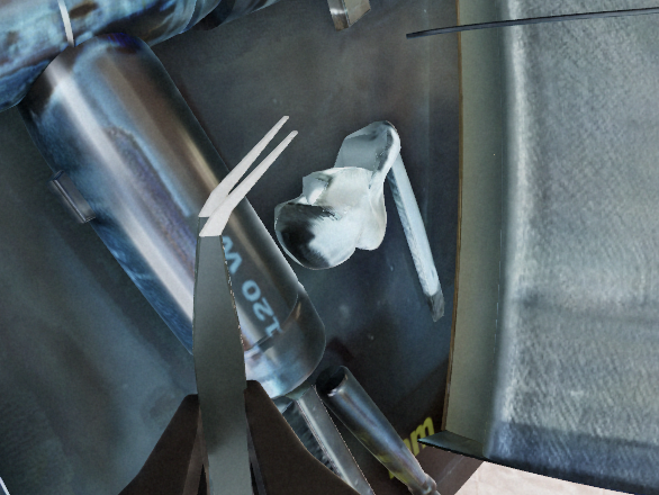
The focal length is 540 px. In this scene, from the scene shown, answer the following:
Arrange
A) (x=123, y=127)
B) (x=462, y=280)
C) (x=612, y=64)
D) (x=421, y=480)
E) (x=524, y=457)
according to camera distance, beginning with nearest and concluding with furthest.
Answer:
(x=123, y=127), (x=612, y=64), (x=524, y=457), (x=421, y=480), (x=462, y=280)

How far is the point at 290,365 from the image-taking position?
6.37 inches

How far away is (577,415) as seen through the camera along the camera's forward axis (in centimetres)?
21.0

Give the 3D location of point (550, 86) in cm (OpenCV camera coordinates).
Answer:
(10.4, -7.2, 22.9)

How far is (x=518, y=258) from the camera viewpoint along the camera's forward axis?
0.239m

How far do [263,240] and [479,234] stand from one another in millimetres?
162

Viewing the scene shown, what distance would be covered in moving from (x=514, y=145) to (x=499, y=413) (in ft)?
0.411

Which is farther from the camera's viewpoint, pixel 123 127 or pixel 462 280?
pixel 462 280

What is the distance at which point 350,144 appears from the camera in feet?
0.751

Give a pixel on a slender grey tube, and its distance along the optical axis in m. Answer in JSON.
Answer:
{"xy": [382, 432], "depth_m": 0.231}

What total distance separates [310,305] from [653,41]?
18.0 centimetres

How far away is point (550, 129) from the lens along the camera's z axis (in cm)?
22.9

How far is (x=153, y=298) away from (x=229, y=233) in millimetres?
30

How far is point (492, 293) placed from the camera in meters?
0.273

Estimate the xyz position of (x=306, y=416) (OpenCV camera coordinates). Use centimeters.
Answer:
(-0.8, 6.6, 20.4)

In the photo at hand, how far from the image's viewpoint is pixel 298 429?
0.204 meters

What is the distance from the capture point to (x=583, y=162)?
217mm

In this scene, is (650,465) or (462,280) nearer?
(650,465)

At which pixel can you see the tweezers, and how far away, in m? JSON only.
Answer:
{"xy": [219, 311], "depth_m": 0.090}
